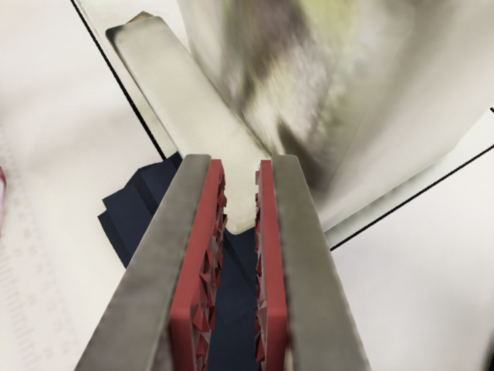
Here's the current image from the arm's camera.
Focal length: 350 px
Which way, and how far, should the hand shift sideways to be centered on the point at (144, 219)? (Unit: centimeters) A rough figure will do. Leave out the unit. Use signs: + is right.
-5

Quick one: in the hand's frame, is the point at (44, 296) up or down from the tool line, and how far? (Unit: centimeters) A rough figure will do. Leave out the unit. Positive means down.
8

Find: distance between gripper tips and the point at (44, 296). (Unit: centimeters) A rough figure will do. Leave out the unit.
13

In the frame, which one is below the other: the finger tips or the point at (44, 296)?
the point at (44, 296)

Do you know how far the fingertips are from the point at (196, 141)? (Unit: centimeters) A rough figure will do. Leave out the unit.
5

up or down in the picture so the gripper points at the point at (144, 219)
down

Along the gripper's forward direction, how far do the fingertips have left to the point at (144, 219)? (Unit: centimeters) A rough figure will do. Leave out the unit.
7

